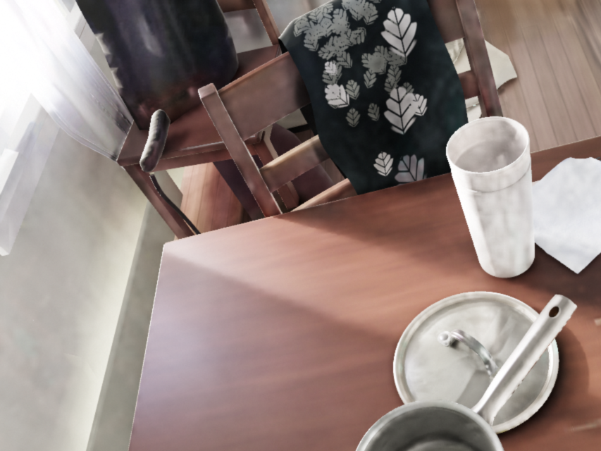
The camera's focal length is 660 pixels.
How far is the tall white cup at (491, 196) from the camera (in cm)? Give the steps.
Physical size: about 8.2 cm
Opposite edges: (460, 199), (532, 194)
Size in pixels = sqrt((532 - 460)^2 + (199 - 194)^2) = 72 px
Distance from the camera = focal length * physical size / size in pixels = 660 * 8.2 / 72 = 75.2 cm
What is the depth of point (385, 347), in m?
0.832
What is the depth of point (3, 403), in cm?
138.0
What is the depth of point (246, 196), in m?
2.047
